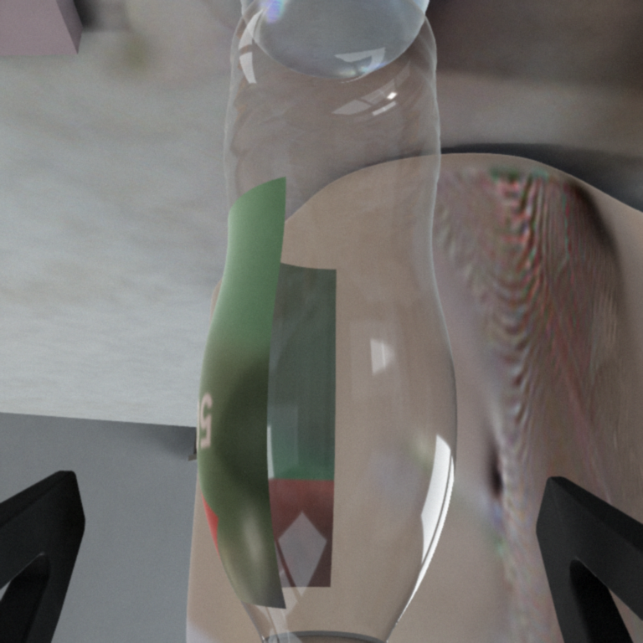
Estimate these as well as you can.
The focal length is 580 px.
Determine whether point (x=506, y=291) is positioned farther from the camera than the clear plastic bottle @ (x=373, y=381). Yes
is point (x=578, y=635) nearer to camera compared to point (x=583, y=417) Yes
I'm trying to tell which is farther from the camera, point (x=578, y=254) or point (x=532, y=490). Point (x=578, y=254)
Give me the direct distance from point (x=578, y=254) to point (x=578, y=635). 18.8 centimetres
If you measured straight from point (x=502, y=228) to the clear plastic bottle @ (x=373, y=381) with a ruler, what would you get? 15.4 centimetres
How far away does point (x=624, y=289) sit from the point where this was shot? 26.0 centimetres
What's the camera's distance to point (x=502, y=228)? 24.5 centimetres
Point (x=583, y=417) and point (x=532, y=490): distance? 4.3 centimetres
